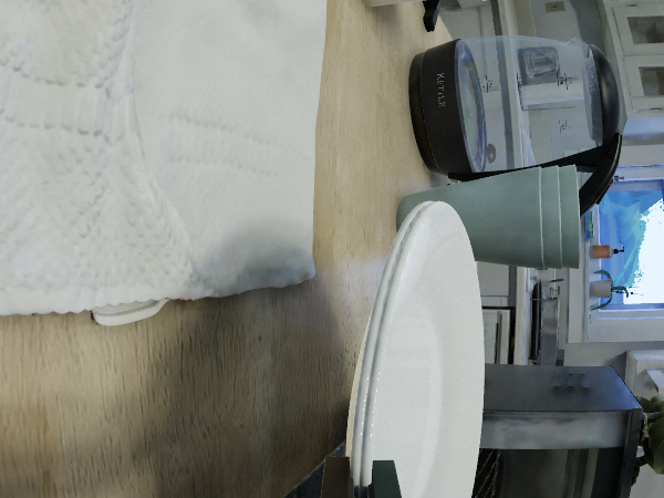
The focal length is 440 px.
* **tool tip to the glass electric kettle at x=548, y=83 along axis:** 246 mm
* **offset from gripper axis to the white plate at x=414, y=367:** 24 mm right, 19 mm up
* **vertical aim offset for the spot at x=213, y=379, gripper frame:** 7 mm up
* **sideways offset of the spot at x=213, y=379 from fingertips:** 65 mm left
* **left-right and up-down from the gripper axis to the glass electric kettle at x=548, y=83:** 188 mm right, 231 mm up
* **the spot at x=54, y=372 in-plane gripper correction:** 102 mm left, 21 mm up
* **left-right and up-down from the gripper axis to the spot at x=336, y=149:** 10 mm left, 142 mm up
